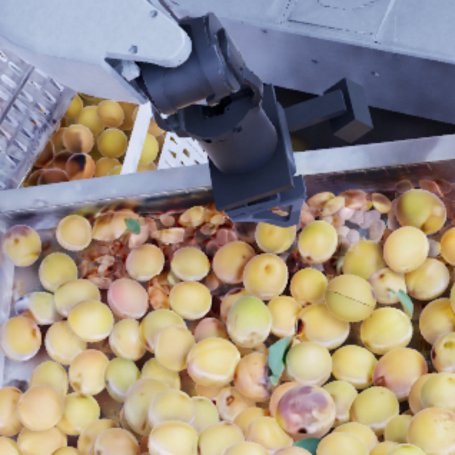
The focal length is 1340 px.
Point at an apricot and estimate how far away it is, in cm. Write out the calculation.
Position in the image: (316, 249)
Edges: (317, 220), (317, 262)
Size in pixels = 262 − 220 = 42 px
Real size ≈ 3.9 cm
Depth = focal length × real size ÷ size in pixels = 1340 × 3.9 ÷ 42 = 124.4 cm
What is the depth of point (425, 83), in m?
1.55
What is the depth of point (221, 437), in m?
1.13
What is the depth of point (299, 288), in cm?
122.6
